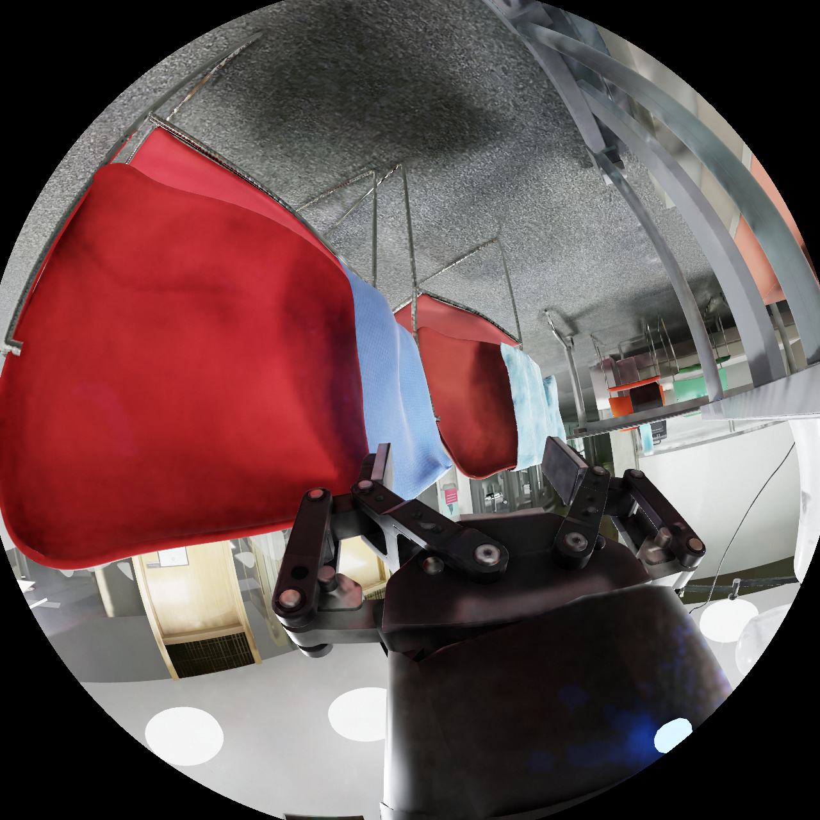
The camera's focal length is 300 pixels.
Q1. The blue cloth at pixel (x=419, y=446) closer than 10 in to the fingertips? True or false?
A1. true

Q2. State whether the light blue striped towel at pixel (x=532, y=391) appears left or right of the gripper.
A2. Looks like right.

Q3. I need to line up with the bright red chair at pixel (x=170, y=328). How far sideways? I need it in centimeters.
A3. It's 19.6 cm left.

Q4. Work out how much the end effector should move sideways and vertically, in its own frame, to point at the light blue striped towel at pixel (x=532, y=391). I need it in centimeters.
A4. Go 20.9 cm right and 7.8 cm down.

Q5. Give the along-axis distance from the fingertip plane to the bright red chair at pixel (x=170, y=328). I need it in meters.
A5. Around 0.006 m forward.

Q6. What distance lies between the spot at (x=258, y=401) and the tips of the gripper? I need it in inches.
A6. About 5.7 in.

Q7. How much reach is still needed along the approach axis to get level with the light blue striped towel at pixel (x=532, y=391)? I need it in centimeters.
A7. 38.8 cm from the fingertips.

